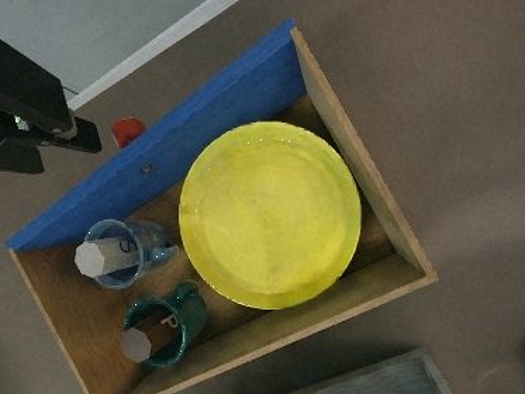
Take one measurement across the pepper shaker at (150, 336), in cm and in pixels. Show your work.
Actual size ≈ 3.4 cm
Edge pixels: (141, 320), (158, 349)
Size in pixels = √((158 - 141)² + (349 - 320)²) = 34 px
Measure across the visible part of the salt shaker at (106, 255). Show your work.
Actual size ≈ 3.6 cm
Edge pixels: (102, 239), (111, 272)
Size in pixels = √((111 - 102)² + (272 - 239)²) = 34 px
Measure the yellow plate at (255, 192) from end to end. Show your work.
Actual size ≈ 18.6 cm
Edge pixels: (204, 149), (336, 281)
Size in pixels = √((336 - 204)² + (281 - 149)²) = 187 px
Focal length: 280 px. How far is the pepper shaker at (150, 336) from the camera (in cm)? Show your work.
Depth = focal length × actual size / size in pixels = 280 × 3.4 / 34 = 28.0 cm
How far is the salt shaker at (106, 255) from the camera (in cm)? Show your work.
Depth = focal length × actual size / size in pixels = 280 × 3.6 / 34 = 29.6 cm
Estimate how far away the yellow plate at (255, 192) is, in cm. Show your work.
Depth = focal length × actual size / size in pixels = 280 × 18.6 / 187 = 27.9 cm
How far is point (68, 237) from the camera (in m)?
0.33
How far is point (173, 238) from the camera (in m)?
0.36
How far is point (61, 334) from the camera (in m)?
0.30
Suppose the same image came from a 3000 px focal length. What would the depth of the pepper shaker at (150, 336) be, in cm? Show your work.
Depth = focal length × actual size / size in pixels = 3000 × 3.4 / 34 = 300.0 cm
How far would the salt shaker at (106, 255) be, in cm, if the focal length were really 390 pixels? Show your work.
Depth = focal length × actual size / size in pixels = 390 × 3.6 / 34 = 41.3 cm
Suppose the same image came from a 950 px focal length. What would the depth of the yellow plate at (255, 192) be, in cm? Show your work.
Depth = focal length × actual size / size in pixels = 950 × 18.6 / 187 = 94.5 cm
